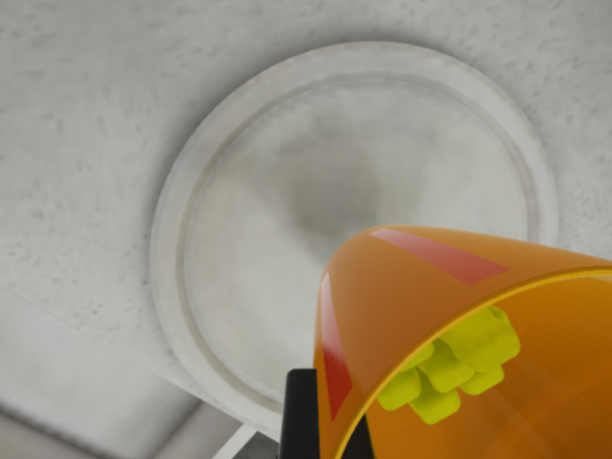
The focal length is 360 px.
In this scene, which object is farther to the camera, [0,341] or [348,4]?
[0,341]

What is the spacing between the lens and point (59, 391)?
342 mm

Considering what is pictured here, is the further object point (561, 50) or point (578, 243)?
point (578, 243)

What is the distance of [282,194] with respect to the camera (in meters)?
0.155

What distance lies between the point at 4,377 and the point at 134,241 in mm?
299

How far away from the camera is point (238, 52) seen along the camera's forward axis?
139 mm

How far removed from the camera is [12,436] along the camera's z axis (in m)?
0.329

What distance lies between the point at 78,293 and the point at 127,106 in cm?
8.3

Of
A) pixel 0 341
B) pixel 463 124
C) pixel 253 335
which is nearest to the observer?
pixel 463 124

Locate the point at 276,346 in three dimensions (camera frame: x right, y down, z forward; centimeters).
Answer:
(-1.5, 5.7, 17.5)

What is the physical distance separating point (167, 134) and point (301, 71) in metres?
0.059

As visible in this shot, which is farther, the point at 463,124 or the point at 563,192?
the point at 563,192

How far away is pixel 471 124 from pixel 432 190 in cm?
3.2

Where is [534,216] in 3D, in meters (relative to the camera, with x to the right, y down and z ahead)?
(0.101, -0.006, 0.158)

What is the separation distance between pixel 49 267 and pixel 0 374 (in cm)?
27.2

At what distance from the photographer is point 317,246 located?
164 mm

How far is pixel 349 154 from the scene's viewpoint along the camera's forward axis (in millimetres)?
154

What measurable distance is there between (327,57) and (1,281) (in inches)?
6.28

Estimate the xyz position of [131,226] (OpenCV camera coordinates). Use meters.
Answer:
(-0.073, -0.001, 0.152)

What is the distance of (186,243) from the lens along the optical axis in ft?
0.469

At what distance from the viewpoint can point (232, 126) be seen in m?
0.128

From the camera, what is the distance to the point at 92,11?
12.9 cm

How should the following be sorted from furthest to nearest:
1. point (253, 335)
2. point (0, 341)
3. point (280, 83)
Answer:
point (0, 341)
point (253, 335)
point (280, 83)
